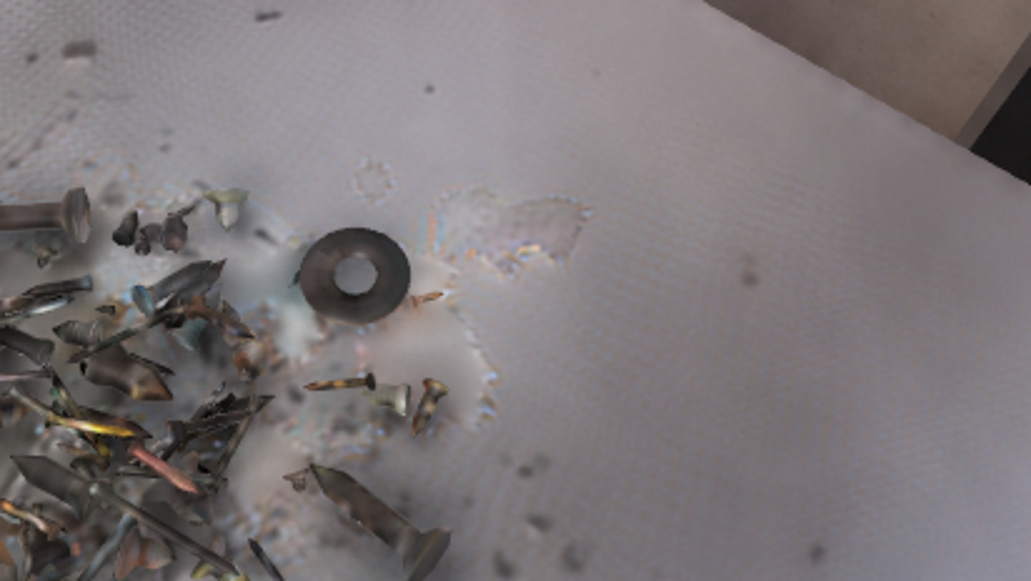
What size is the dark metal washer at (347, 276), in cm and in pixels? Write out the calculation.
Real size: about 2.0 cm
Edges: (300, 276), (409, 276)
Apparent size = 409 - 300 = 109 px
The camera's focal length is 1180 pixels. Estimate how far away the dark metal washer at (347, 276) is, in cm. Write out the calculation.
Distance = focal length * real size / apparent size = 1180 * 2.0 / 109 = 21.7 cm
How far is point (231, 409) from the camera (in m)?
0.20
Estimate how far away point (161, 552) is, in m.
0.19
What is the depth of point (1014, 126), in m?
0.34
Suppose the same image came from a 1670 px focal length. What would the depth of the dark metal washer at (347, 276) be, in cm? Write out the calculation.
Distance = focal length * real size / apparent size = 1670 * 2.0 / 109 = 30.6 cm
